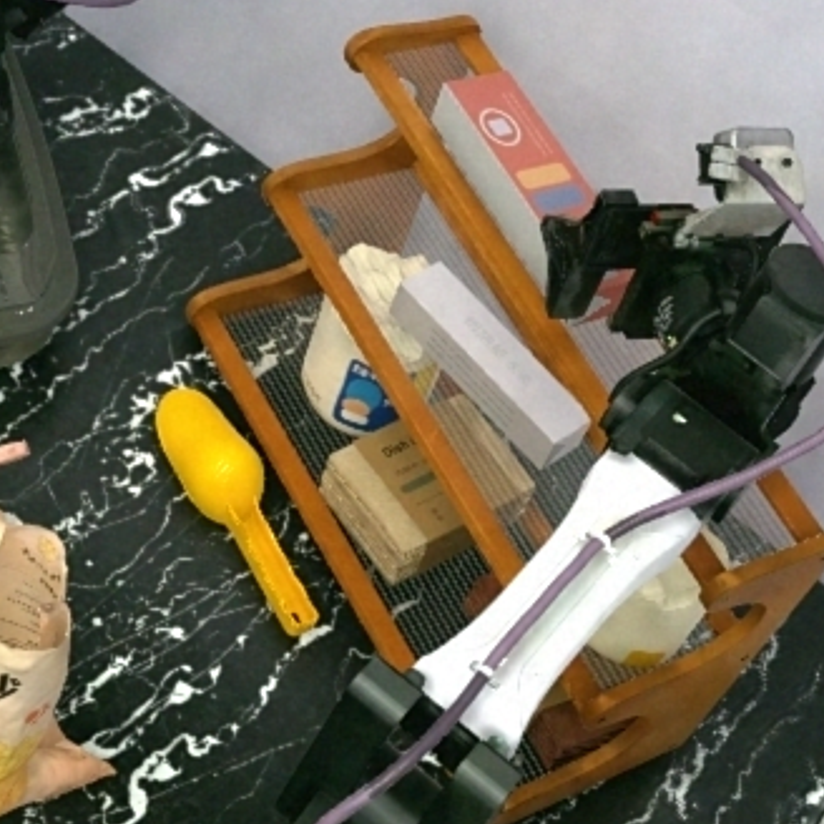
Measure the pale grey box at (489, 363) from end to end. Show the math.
Actual size ≈ 17.5 cm
Endpoints: (407, 277), (571, 449)
Size in pixels = √((571 - 407)² + (449 - 277)²) = 238 px
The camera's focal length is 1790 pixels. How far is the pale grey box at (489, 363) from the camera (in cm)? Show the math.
Distance from the camera = focal length × actual size / size in pixels = 1790 × 17.5 / 238 = 131.6 cm
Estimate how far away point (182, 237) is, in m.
1.506
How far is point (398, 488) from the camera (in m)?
1.343
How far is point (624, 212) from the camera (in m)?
1.026
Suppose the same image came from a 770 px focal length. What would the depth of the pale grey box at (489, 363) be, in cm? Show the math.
Distance from the camera = focal length × actual size / size in pixels = 770 × 17.5 / 238 = 56.6 cm
